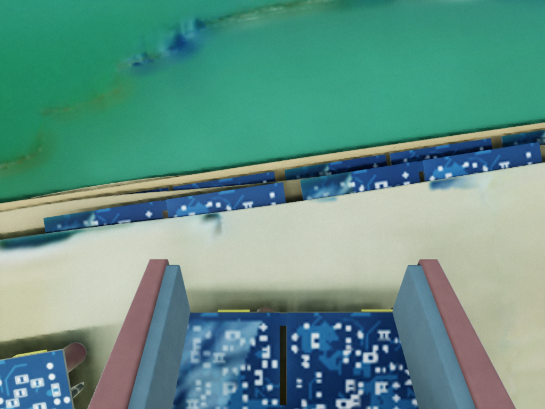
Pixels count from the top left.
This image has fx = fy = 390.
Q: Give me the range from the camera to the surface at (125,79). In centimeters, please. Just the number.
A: 24.8
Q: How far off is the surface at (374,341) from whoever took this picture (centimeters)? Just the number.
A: 12.6
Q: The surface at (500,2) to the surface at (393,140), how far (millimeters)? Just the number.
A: 111
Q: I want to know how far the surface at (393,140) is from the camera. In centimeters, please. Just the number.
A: 24.8
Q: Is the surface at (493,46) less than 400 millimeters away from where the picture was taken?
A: yes
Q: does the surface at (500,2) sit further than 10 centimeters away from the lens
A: yes
